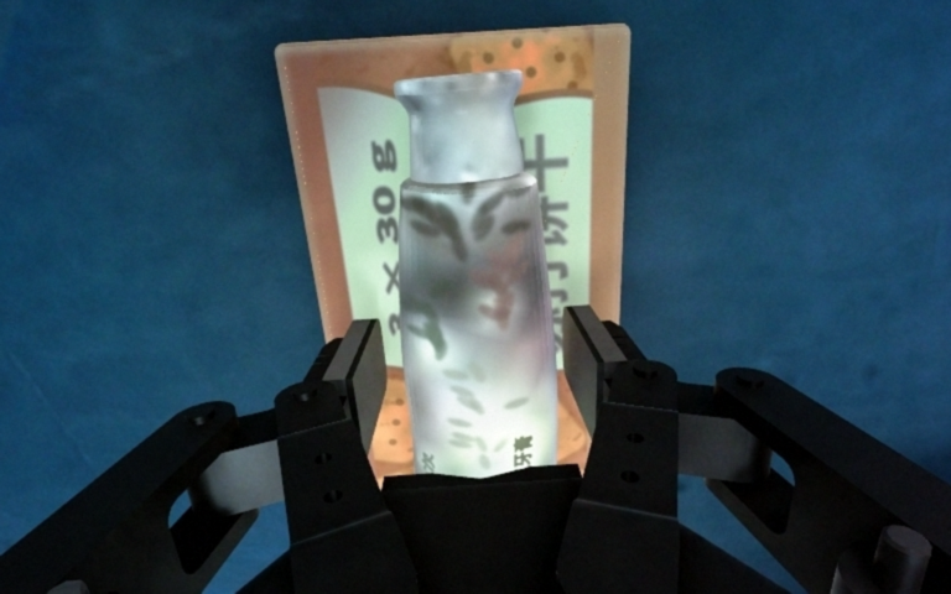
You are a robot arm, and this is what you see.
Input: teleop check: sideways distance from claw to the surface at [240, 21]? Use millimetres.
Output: 70 mm left
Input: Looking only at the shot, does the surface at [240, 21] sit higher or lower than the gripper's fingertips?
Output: higher
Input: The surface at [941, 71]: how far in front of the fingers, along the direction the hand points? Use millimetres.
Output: roughly 50 mm
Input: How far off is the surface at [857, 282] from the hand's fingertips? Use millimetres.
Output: roughly 154 mm
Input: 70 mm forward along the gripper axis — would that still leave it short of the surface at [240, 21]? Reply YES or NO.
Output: NO
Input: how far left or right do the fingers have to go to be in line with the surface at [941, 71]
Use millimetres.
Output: 155 mm right
